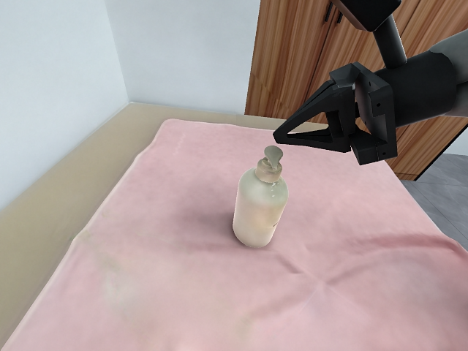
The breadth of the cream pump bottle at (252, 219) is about 6.9 cm.
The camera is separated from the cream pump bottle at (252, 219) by 27.7 cm.
